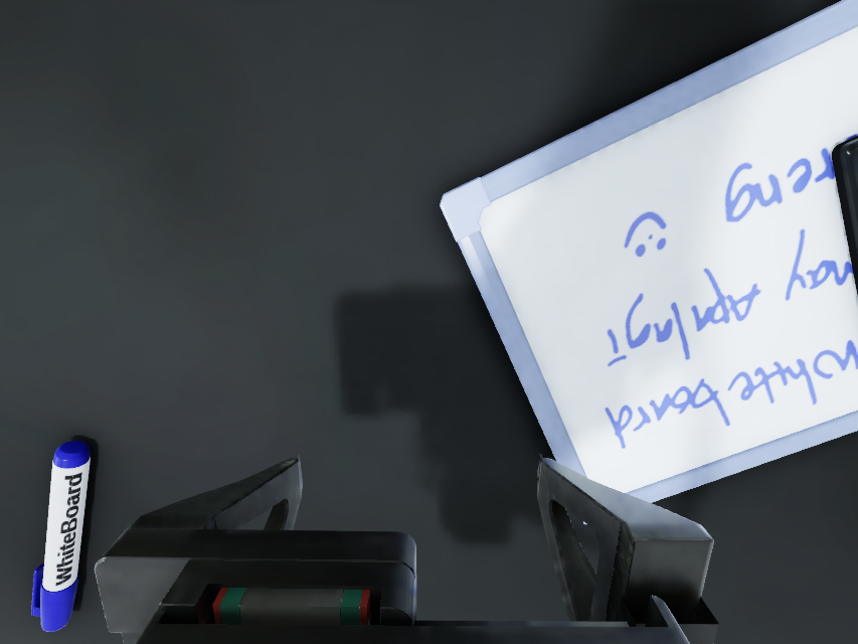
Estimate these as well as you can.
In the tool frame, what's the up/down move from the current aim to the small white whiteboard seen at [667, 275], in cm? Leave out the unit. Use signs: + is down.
-6.9
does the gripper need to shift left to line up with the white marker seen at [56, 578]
yep
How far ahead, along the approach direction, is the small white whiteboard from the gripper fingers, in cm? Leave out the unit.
5.3
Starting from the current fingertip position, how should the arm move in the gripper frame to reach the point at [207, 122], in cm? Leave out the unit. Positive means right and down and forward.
-9.4, -13.6, 6.2
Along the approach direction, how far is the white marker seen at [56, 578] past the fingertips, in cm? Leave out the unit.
6.1
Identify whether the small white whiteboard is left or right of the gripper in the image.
right
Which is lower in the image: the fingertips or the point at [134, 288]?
the fingertips
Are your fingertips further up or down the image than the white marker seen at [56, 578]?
up
